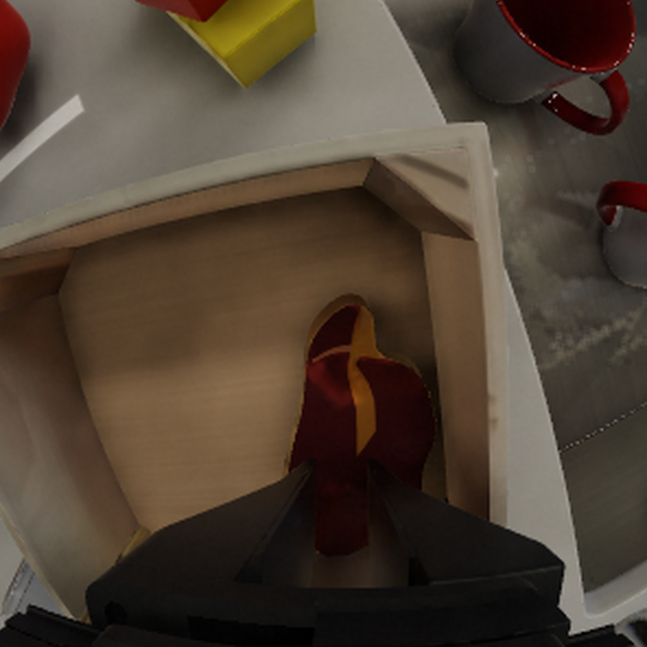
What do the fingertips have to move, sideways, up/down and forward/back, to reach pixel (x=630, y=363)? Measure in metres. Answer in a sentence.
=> The hand-frame displacement from the fingertips to pixel (x=630, y=363) is 0.25 meters right, 0.03 meters up and 0.19 meters forward.
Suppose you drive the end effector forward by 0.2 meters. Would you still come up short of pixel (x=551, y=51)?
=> No
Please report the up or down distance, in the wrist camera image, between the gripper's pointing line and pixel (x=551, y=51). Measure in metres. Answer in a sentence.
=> The vertical component of pixel (x=551, y=51)'s offset from the gripper axis, in the wrist image, is 0.25 meters up.
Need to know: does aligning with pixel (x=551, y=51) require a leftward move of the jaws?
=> No
